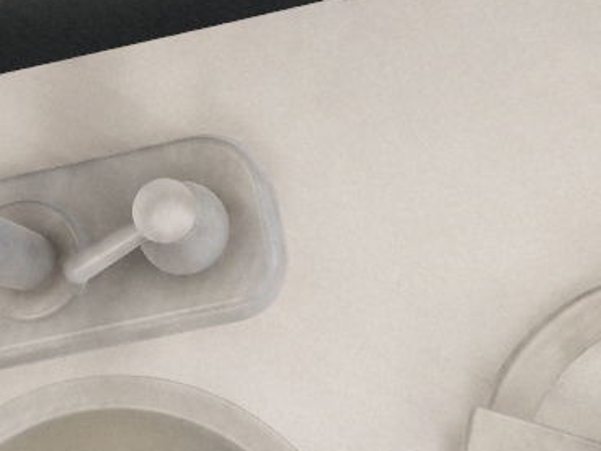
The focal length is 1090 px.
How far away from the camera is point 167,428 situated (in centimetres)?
36.6

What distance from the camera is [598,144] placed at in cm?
35.4

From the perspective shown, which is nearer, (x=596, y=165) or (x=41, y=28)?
(x=596, y=165)

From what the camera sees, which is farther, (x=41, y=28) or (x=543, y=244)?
(x=41, y=28)

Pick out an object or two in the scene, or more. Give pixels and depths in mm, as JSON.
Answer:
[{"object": "tap handle", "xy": [164, 209], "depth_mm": 290}]

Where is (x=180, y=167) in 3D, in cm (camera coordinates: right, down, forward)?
(-3.8, -1.8, 34.0)

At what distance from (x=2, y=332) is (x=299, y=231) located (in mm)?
100

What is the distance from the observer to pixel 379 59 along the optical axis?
359mm

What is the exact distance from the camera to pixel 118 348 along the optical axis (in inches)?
13.74

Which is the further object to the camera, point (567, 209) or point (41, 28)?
point (41, 28)

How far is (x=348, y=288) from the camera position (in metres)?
0.350

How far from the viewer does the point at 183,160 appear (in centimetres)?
34.1

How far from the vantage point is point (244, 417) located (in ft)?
1.130

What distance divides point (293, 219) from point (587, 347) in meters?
0.098

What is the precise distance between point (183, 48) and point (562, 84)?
12.2cm

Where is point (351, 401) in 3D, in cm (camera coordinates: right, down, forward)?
(1.6, 5.6, 34.6)

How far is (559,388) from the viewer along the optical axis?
34.4 cm

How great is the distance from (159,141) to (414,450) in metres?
0.128
